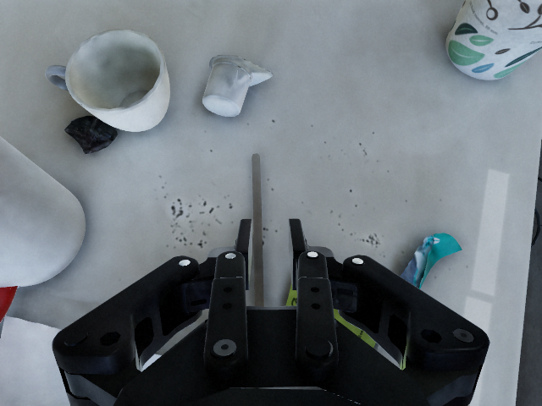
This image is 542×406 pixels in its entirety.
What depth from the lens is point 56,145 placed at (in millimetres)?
262

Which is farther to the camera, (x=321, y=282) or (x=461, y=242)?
(x=461, y=242)

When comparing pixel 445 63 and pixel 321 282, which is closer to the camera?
pixel 321 282

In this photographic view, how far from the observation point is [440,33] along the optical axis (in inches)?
11.56

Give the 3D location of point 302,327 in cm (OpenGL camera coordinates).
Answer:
(0.9, -3.7, -10.4)

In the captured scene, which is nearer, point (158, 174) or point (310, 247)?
point (310, 247)

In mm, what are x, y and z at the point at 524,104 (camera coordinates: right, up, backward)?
(197, 77, -274)

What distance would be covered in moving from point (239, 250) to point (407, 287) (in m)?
0.072

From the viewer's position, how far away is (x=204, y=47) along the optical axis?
0.289m

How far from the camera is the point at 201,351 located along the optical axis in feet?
0.342

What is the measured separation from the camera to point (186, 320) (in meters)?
0.146

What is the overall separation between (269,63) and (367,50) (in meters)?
0.081

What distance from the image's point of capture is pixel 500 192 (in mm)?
252

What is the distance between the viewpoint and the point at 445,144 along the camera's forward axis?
26.3 centimetres

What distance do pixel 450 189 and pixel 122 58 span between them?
0.830 ft

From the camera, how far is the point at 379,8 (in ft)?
0.989

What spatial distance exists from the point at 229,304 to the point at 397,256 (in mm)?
159
